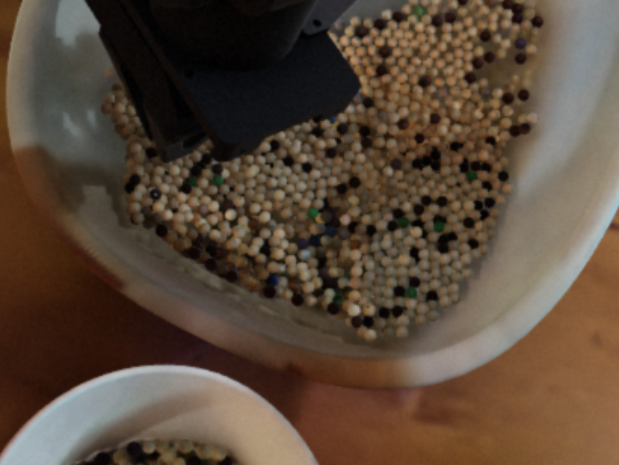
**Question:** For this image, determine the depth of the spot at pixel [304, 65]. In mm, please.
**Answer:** Its depth is about 323 mm.

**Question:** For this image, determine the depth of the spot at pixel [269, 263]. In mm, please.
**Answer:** Its depth is about 403 mm.

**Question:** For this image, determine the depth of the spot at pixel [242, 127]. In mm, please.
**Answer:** Its depth is about 302 mm.

